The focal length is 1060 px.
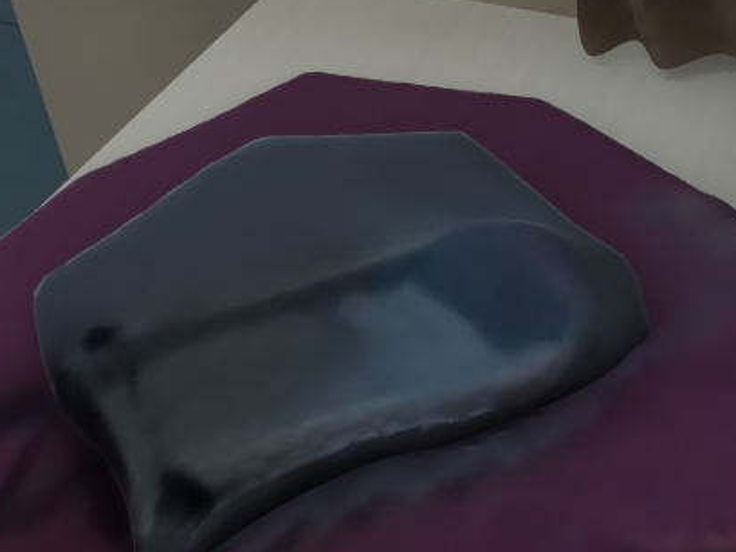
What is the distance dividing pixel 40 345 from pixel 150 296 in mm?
55

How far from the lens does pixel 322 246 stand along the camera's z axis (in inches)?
14.33

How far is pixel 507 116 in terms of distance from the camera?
0.473 metres

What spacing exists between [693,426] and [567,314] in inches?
2.11

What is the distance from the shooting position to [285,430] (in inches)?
12.22

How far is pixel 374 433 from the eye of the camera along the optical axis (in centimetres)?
31.5

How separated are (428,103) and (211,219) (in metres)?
0.148

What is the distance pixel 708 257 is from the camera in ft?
1.289

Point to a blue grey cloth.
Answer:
[379,332]

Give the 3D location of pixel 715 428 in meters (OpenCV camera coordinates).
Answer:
(0.107, 0.047, 0.324)

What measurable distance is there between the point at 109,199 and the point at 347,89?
0.124 metres

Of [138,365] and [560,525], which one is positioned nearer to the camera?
[560,525]

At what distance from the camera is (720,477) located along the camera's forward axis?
31.6cm

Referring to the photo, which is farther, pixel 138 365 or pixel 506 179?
pixel 506 179

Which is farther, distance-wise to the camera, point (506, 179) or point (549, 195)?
point (549, 195)

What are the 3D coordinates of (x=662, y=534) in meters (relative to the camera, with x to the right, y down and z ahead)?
(0.086, 0.076, 0.308)

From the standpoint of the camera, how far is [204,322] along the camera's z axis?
335mm

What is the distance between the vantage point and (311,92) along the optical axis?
0.500m
